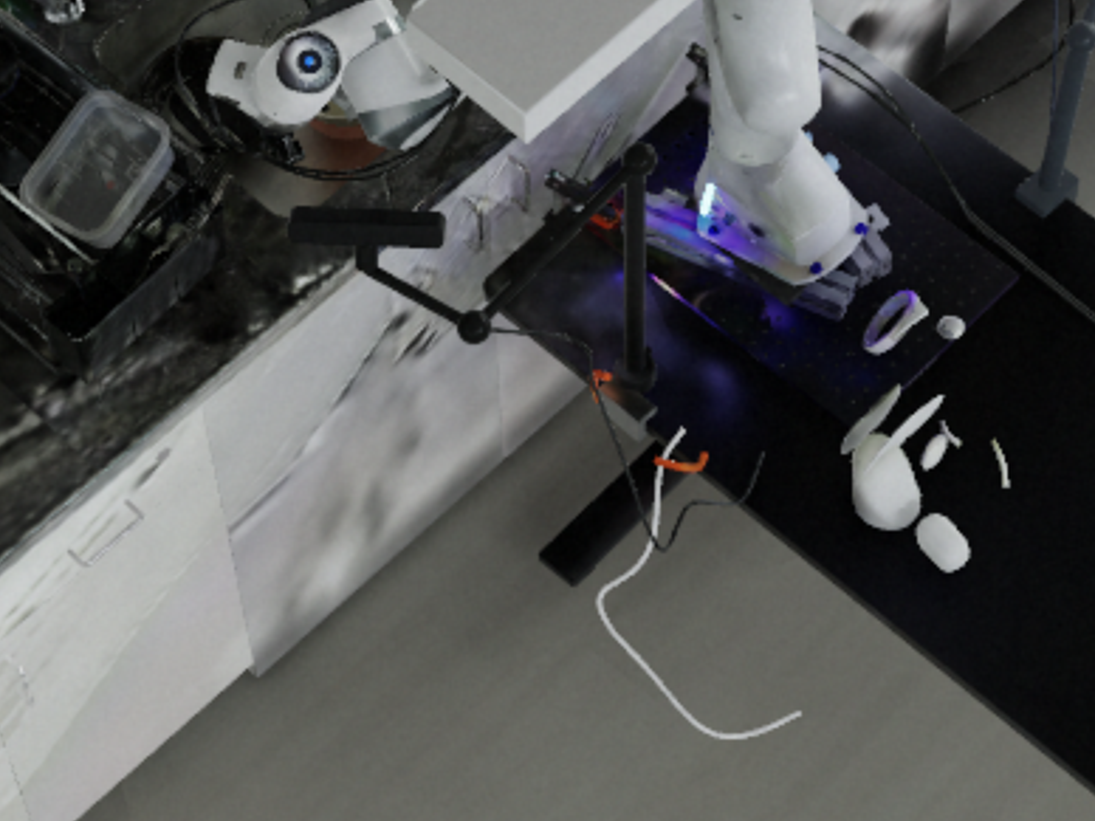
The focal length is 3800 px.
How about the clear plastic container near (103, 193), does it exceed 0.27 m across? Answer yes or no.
No.
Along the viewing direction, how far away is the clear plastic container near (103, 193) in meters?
The depth is 4.59 m.
